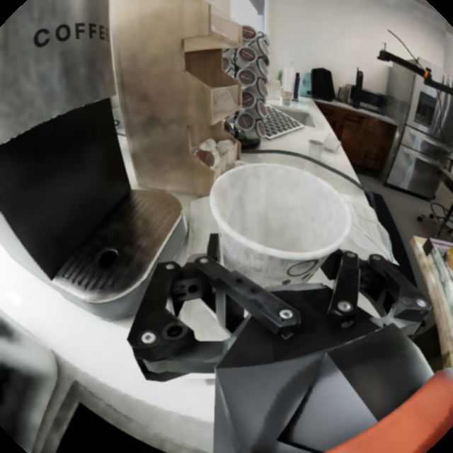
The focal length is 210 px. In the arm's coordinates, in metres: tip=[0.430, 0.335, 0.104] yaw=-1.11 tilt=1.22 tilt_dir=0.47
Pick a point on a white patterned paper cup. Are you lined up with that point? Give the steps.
White patterned paper cup: at (267, 242)
Going straight down, the gripper lands at: (259, 274)
Gap right in the image ≈ 0.007 m
Gap up in the image ≈ 0.017 m
Image right, in the arm's axes = (cos(yaw), sin(yaw)) = (cos(-1.11), sin(-1.11)) = (0.445, -0.896)
Image up, in the arm's axes = (-sin(yaw), cos(yaw)) = (0.896, 0.445)
Move = gap right * image right + gap up * image up = 0.007 * (0.445, -0.896) + 0.017 * (0.896, 0.445) = (0.018, 0.001) m
Target = tip + move = (0.430, 0.335) + (0.018, 0.001) = (0.448, 0.336) m
Length of the move = sqrt(0.018^2 + 0.001^2) = 0.018 m
Lined up (within 0.02 m)? 0.018 < 0.02, so yes
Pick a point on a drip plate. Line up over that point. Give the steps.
Drip plate: at (128, 242)
Going straight down, the gripper lands at: (259, 274)
Gap right in the image ≈ -0.149 m
Gap up in the image ≈ 0.045 m
Image right, in the arm's axes = (cos(yaw), sin(yaw)) = (cos(-1.11), sin(-1.11)) = (0.445, -0.896)
Image up, in the arm's axes = (-sin(yaw), cos(yaw)) = (0.896, 0.445)
Move = gap right * image right + gap up * image up = -0.149 * (0.445, -0.896) + 0.045 * (0.896, 0.445) = (-0.026, 0.154) m
Target = tip + move = (0.430, 0.335) + (-0.026, 0.154) = (0.404, 0.489) m
Length of the move = sqrt((-0.026)^2 + 0.154^2) = 0.156 m
Lined up before the move (within 0.02 m)? 0.156 >= 0.02, so no
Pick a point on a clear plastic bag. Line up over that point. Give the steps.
Clear plastic bag: at (365, 227)
Going straight down, the gripper lands at: (259, 274)
Gap right in the image ≈ 0.107 m
Gap up in the image ≈ 0.008 m
Image right, in the arm's axes = (cos(yaw), sin(yaw)) = (cos(-1.11), sin(-1.11)) = (0.445, -0.896)
Image up, in the arm's axes = (-sin(yaw), cos(yaw)) = (0.896, 0.445)
Move = gap right * image right + gap up * image up = 0.107 * (0.445, -0.896) + 0.008 * (0.896, 0.445) = (0.055, -0.092) m
Target = tip + move = (0.430, 0.335) + (0.055, -0.092) = (0.485, 0.243) m
Length of the move = sqrt(0.055^2 + (-0.092)^2) = 0.107 m
Lined up before the move (within 0.02 m)? 0.107 >= 0.02, so no
